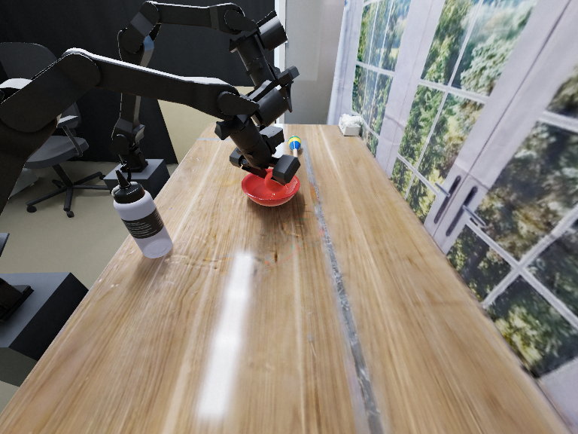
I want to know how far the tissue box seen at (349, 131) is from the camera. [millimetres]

1030mm from the camera.

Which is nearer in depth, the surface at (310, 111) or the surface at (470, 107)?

It's the surface at (470, 107).

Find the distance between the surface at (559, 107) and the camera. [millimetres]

About 307mm.

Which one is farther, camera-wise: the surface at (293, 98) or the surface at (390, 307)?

That's the surface at (293, 98).

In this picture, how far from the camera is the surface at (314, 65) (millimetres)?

Approximately 1989mm.

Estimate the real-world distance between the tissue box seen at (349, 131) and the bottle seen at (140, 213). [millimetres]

approx 917mm

